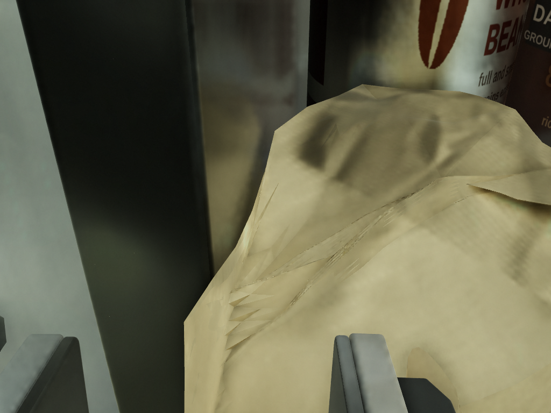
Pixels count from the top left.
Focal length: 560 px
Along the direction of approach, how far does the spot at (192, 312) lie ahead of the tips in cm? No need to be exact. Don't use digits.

One centimetre

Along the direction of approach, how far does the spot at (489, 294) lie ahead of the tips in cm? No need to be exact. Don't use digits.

Five centimetres

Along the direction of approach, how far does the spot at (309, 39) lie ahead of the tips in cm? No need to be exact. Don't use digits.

Nineteen centimetres

